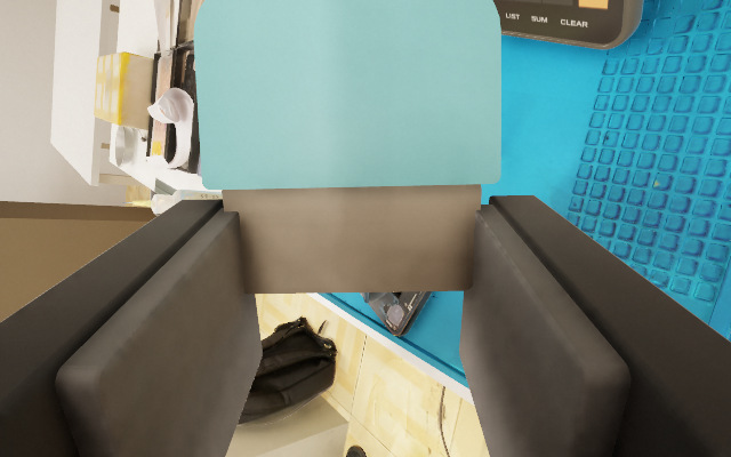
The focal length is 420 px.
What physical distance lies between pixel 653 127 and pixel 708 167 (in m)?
0.03

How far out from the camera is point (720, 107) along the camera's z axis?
163mm

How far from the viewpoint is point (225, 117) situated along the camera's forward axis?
0.06 meters

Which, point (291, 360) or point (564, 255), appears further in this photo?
point (291, 360)

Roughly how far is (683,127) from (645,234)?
46 millimetres

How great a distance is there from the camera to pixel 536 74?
0.718 feet

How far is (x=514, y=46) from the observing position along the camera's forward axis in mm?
228

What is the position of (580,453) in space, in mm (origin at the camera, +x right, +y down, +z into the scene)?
(16, 16, 31)

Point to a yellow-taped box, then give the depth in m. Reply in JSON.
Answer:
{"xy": [119, 70], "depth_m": 0.674}

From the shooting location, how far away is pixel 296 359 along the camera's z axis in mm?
1444

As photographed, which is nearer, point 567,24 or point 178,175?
point 567,24

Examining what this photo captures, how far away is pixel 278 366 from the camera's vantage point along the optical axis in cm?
145.5

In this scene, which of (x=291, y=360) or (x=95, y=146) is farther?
(x=291, y=360)

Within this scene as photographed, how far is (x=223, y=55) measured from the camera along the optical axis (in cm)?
5.5

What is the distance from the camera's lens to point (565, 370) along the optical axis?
0.03 m

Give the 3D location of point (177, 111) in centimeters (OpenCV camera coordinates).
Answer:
(-25.5, -15.9, 57.6)

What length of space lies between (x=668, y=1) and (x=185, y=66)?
601 mm
